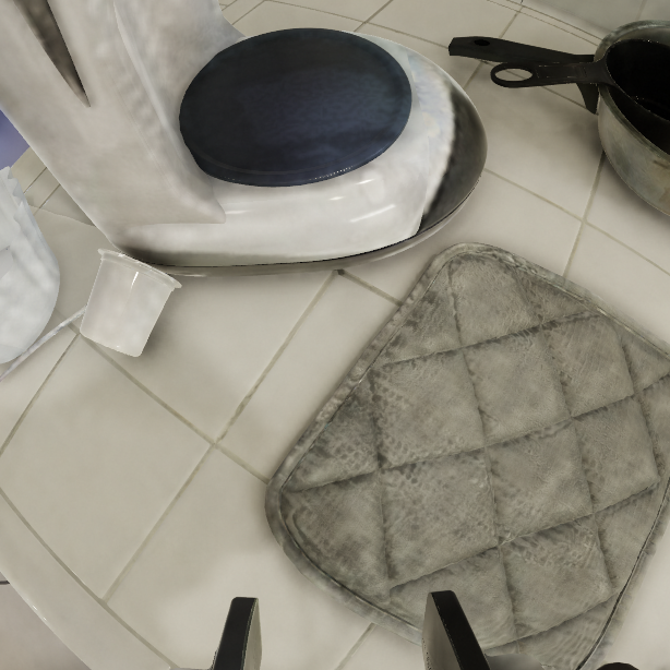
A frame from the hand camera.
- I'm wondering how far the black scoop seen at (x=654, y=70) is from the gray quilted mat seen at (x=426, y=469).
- Approx. 319 mm
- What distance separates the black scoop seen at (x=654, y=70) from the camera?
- Approx. 233 mm
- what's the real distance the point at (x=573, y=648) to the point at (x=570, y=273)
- Approx. 201 mm
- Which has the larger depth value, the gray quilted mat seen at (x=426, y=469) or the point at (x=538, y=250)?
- The point at (x=538, y=250)
